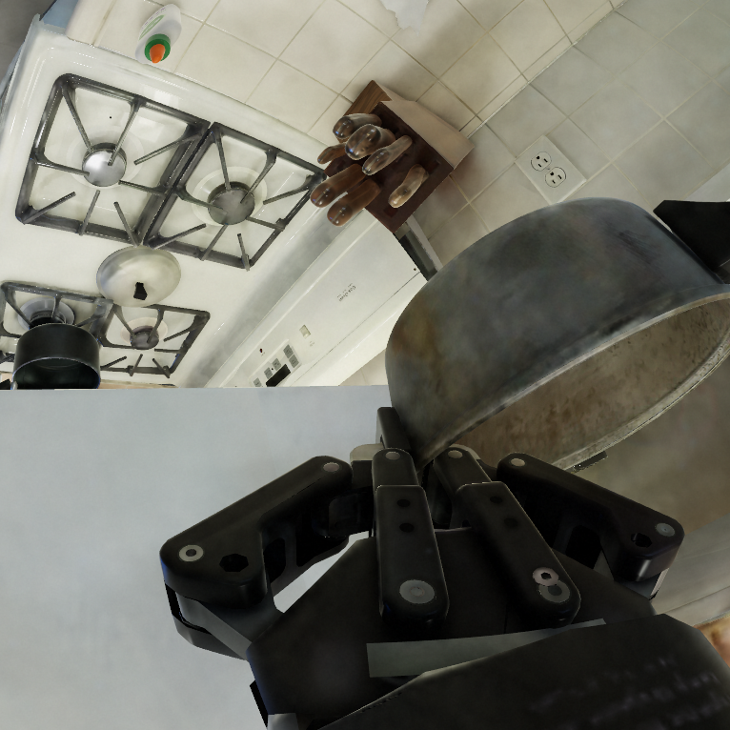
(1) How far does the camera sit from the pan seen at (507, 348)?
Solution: approximately 116 millimetres
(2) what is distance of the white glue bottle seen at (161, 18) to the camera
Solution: approximately 332 millimetres
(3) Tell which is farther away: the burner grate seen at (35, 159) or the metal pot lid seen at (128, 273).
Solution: the metal pot lid
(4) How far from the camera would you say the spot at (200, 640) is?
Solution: approximately 81 millimetres
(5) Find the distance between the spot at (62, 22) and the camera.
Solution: approximately 354 millimetres
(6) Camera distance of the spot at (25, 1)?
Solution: approximately 699 millimetres
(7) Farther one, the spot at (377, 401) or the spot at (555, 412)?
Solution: the spot at (377, 401)
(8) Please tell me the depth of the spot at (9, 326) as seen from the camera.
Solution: approximately 715 millimetres
